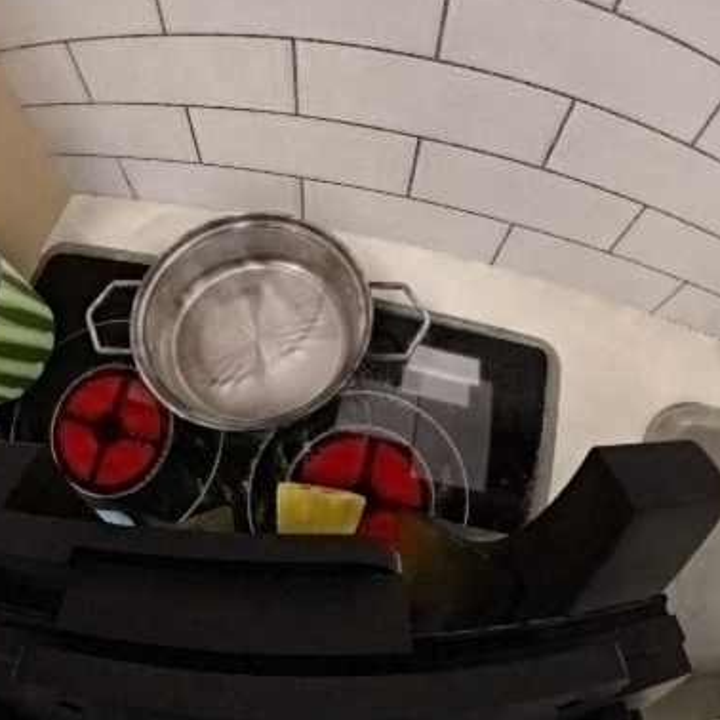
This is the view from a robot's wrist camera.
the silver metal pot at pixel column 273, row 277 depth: 222 mm
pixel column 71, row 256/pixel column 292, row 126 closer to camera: pixel column 292, row 126
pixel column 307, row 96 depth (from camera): 164 mm
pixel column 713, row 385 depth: 227 mm
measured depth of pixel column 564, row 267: 226 mm
